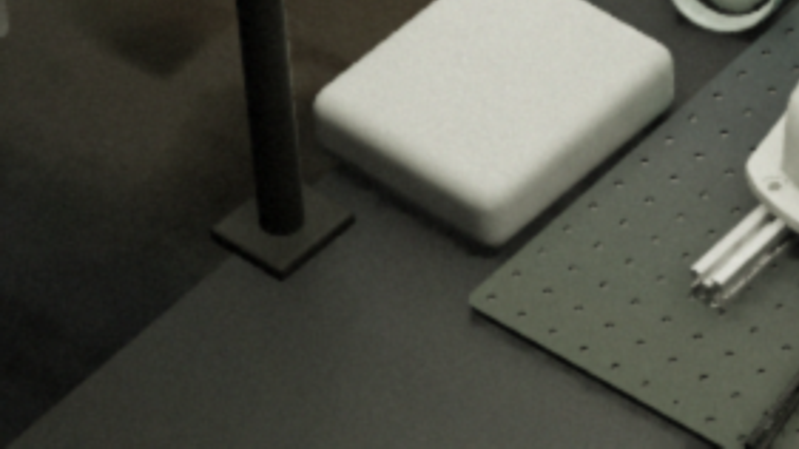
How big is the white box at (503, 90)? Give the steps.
Real span ≈ 18.5 cm
Opposite edges: (384, 190), (600, 11)
Apparent span = √((600 − 384)² + (190 − 11)²) = 281 px
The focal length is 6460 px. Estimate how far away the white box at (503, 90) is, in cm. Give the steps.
Depth = focal length × real span ÷ apparent span = 6460 × 18.5 ÷ 281 = 425.3 cm
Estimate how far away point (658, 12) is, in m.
4.277
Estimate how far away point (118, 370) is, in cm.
402.6
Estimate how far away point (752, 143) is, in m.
4.163
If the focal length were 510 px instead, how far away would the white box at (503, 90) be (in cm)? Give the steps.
Depth = focal length × real span ÷ apparent span = 510 × 18.5 ÷ 281 = 33.6 cm
